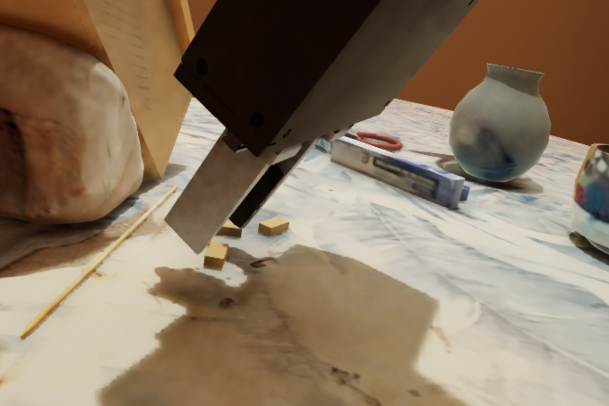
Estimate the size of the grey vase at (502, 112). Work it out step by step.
Actual size ~ 12.0 cm
Opposite edges: (491, 180), (510, 67)
Apparent size = sqrt((510 - 491)**2 + (180 - 67)**2) = 115 px
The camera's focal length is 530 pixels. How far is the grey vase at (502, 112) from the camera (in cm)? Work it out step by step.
Depth = focal length * actual size / apparent size = 530 * 12.0 / 115 = 55.3 cm
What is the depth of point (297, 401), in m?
0.195
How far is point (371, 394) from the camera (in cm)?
20.6
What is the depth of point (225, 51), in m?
0.176
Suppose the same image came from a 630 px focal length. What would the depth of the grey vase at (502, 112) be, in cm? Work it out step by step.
Depth = focal length * actual size / apparent size = 630 * 12.0 / 115 = 65.7 cm
